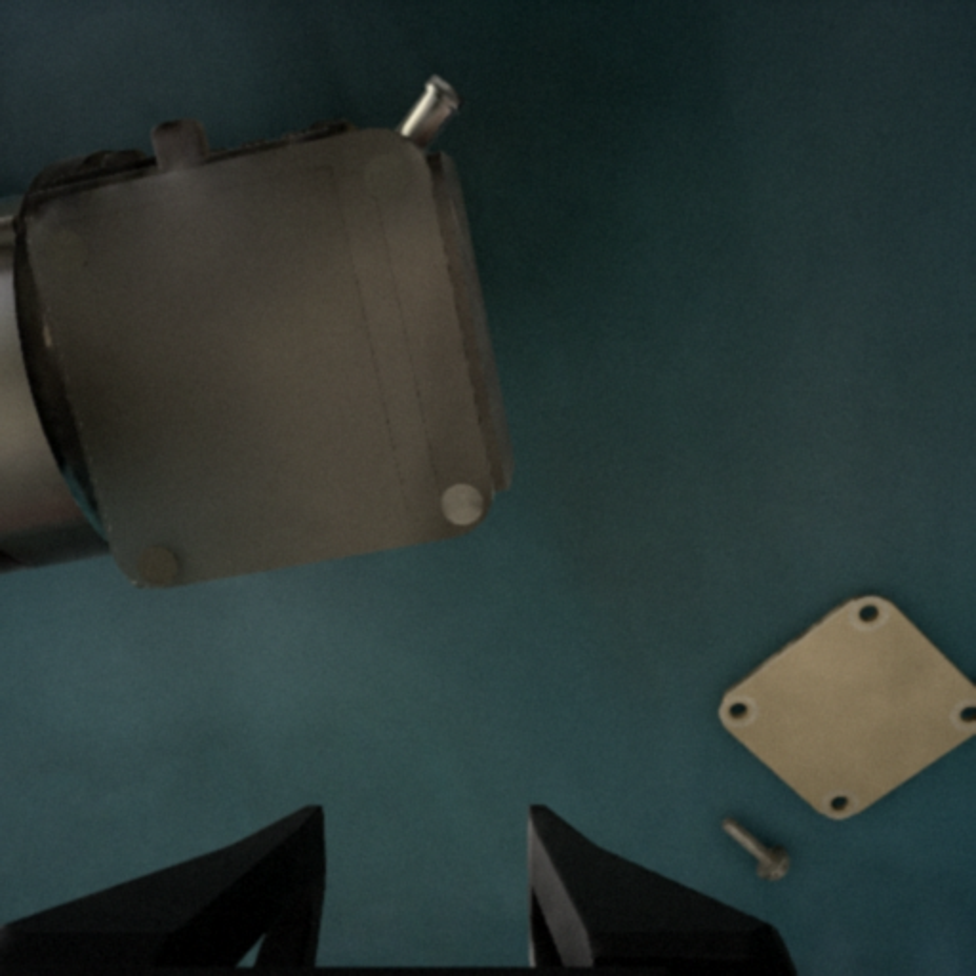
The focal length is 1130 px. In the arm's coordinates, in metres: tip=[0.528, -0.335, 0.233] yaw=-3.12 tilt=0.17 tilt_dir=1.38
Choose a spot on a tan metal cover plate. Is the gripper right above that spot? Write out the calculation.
Tan metal cover plate: at (843, 734)
Where the gripper would land: (476, 437)
Offset right in the picture ~ 0.125 m
Offset up in the picture ~ -0.106 m
Picture right, in the arm's axes = (cos(yaw), sin(yaw)) = (cos(-3.12), sin(-3.12)) = (-1.000, -0.022)
Picture up, in the arm's axes = (-sin(yaw), cos(yaw)) = (0.022, -1.000)
Move = offset right * picture right + offset up * picture up = 0.125 * (-1.000, -0.022) + (-0.106) * (0.022, -1.000) = (-0.127, 0.103) m
New position = tip + move = (0.528, -0.335) + (-0.127, 0.103) = (0.401, -0.232) m
Distance to move = sqrt((-0.127)**2 + 0.103**2) = 0.164 m
Lined up (within 0.02 m)? 0.164 >= 0.02, so no
